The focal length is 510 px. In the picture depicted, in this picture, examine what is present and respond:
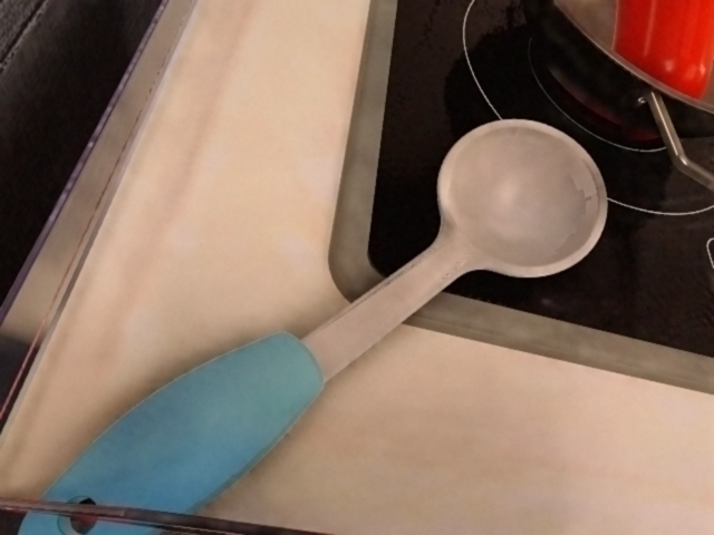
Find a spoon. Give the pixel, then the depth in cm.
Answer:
[235,399], 8.6 cm

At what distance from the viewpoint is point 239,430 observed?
8.4cm

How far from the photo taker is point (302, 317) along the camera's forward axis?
0.358ft

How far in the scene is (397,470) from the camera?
100mm

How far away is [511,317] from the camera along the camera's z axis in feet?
0.39

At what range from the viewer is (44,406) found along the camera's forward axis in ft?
0.29

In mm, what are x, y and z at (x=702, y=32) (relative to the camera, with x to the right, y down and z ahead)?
(95, -64, 141)

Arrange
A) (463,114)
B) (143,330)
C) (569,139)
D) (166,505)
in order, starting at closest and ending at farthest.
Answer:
1. (166,505)
2. (143,330)
3. (569,139)
4. (463,114)

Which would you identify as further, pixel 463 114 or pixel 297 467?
pixel 463 114

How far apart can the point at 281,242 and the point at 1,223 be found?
180mm

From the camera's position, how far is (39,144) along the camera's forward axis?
0.24 metres

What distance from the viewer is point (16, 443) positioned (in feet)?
0.28

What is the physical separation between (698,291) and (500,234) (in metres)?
0.06

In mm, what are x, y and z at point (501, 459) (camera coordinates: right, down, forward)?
(30, 40, 107)

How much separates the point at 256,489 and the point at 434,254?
59 mm

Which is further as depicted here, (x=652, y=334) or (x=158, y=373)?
(x=652, y=334)

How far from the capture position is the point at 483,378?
11.4 centimetres

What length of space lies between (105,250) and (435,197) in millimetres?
77
